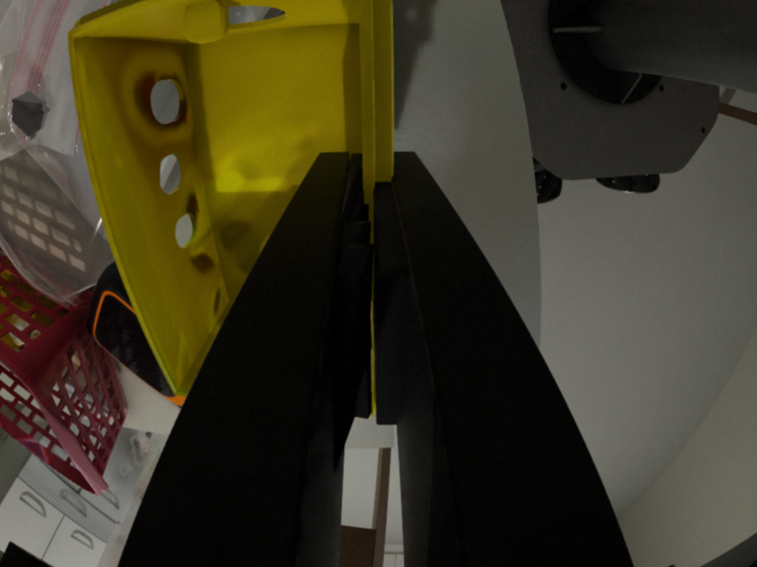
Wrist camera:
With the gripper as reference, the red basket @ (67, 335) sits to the left.
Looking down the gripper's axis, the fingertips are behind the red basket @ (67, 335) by 4.2 centimetres.
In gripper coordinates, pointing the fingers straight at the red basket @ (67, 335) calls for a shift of 17.7 centimetres to the left and 9.2 centimetres down.
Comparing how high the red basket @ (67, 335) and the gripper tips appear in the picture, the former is lower.
